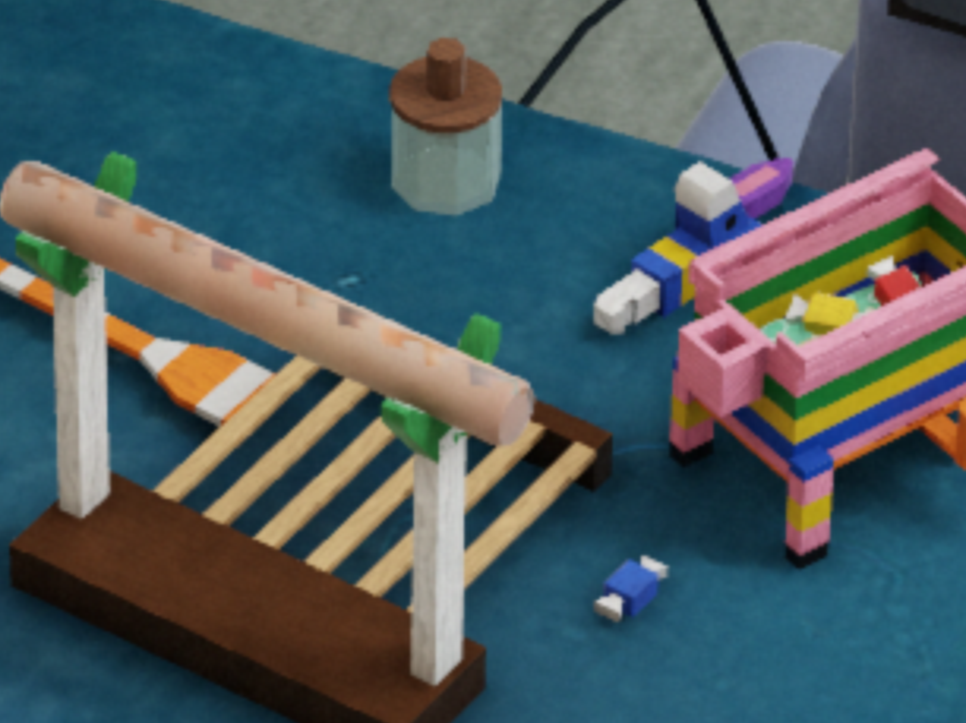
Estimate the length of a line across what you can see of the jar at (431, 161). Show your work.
Real size ≈ 4.8 cm
Edges: (392, 161), (501, 161)
Size in pixels = 501 - 392 = 109 px
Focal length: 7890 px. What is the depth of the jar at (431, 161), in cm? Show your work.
Distance = focal length × real size / size in pixels = 7890 × 4.8 / 109 = 347.4 cm
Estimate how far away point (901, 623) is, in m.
3.317
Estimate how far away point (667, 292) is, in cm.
345.3
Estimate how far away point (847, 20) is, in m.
4.809
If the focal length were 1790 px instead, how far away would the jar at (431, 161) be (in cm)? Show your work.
Distance = focal length × real size / size in pixels = 1790 × 4.8 / 109 = 78.8 cm
